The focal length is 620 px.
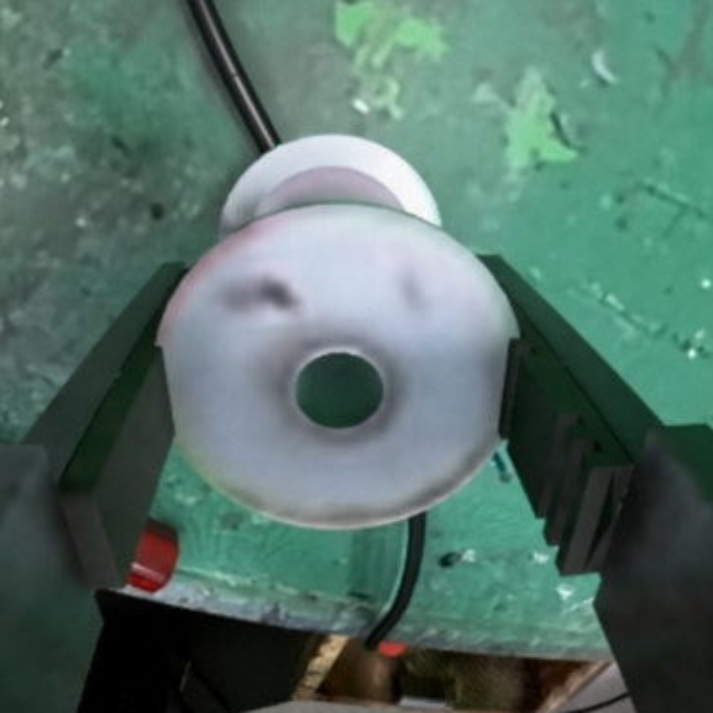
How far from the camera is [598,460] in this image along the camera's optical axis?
46 millimetres

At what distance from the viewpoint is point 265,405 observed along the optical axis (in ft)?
0.228

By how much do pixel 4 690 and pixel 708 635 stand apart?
0.147 ft

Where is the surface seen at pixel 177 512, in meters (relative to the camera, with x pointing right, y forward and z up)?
(-0.062, 0.206, -0.054)

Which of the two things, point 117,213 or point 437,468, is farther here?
point 117,213

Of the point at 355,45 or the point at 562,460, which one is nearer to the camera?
the point at 562,460

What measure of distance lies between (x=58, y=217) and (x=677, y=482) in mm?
173

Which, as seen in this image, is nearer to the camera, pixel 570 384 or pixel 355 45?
pixel 570 384

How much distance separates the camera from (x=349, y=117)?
16.5 cm

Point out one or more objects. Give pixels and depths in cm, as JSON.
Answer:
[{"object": "white spool", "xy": [386, 355], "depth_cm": 6.7}]

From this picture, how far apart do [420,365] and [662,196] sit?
159mm

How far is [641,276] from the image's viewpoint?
0.194 m

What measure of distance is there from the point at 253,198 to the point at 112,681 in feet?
2.679

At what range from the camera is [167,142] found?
0.529ft

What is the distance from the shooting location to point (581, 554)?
0.162 feet

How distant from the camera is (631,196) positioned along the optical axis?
0.183m

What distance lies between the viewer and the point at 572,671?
0.435m

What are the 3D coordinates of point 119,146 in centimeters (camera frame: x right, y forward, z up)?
(-6.6, 16.0, 6.0)
